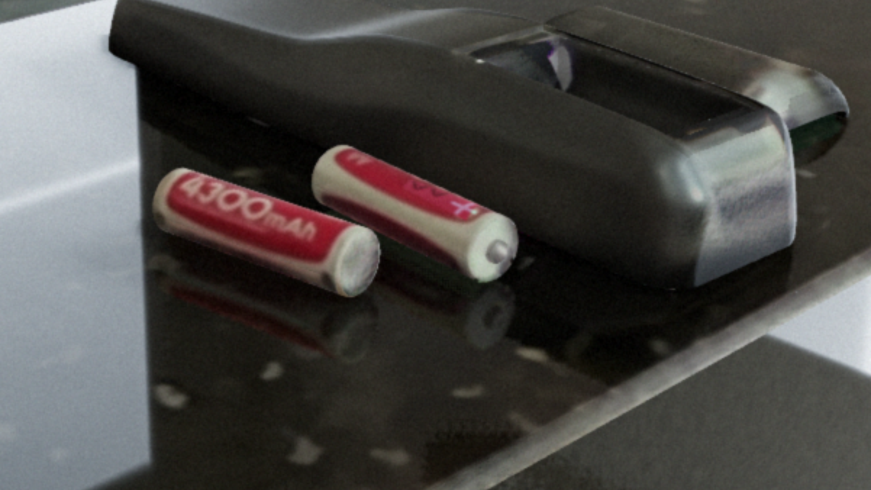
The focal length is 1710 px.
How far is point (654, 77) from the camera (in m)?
0.38
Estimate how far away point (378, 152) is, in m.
0.40
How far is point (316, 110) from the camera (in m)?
0.41
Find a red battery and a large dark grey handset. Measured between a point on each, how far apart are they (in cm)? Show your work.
Red battery: at (370, 197), depth ≈ 36.3 cm
Large dark grey handset: at (670, 138), depth ≈ 34.2 cm
Gap in the image plane ≈ 6.0 cm
Depth gap = 36.3 - 34.2 = 2.1 cm
Distance = sqrt(gap in the image plane^2 + depth gap^2) = sqrt(6.0^2 + 2.1^2) = 6.4 cm
